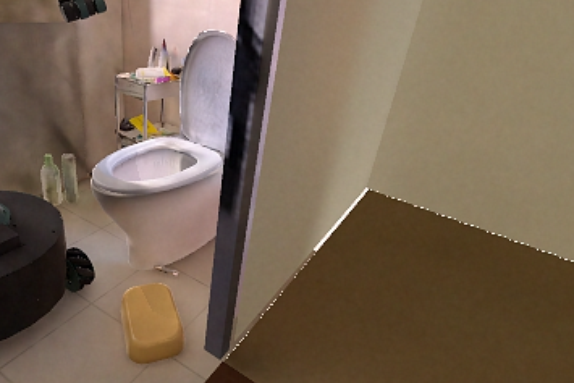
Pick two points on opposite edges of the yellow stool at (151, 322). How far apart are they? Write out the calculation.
Real size ≈ 16.5 cm
Edges: (123, 328), (179, 317)
Size in pixels = √((179 - 123)² + (328 - 317)²) = 57 px
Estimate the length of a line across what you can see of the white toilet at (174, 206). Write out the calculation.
Real size ≈ 47.9 cm
Edges: (142, 142), (196, 250)
Size in pixels = √((196 - 142)² + (250 - 142)²) = 121 px
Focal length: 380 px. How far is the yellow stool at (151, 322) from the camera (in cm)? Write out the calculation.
Depth = focal length · real size / size in pixels = 380 · 16.5 / 57 = 110.0 cm
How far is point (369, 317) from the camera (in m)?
1.35
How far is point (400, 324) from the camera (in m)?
1.34
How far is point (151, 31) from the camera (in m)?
1.76
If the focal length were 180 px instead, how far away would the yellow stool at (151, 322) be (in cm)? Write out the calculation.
Depth = focal length · real size / size in pixels = 180 · 16.5 / 57 = 52.1 cm
